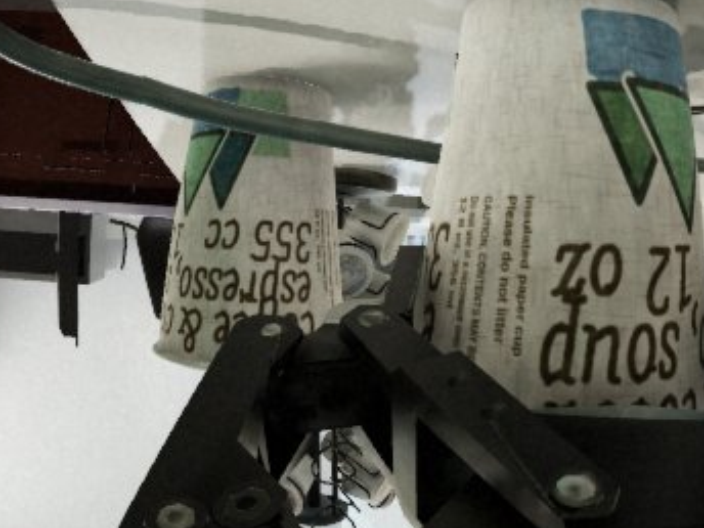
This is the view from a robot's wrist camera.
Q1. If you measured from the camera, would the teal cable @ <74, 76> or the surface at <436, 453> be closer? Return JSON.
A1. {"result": "surface at <436, 453>"}

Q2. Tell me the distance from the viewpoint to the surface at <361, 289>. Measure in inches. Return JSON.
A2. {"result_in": 20.8}

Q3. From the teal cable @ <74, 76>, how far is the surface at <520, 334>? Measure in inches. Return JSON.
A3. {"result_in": 5.8}

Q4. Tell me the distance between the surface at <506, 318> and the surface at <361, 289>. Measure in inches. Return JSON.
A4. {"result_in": 16.0}

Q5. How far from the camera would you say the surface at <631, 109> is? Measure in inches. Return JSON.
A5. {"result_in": 4.7}

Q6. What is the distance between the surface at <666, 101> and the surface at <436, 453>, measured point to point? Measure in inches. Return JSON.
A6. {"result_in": 3.6}

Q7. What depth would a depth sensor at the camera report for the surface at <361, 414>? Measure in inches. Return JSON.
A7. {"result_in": 4.7}

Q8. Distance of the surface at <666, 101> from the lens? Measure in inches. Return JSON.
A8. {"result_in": 4.8}

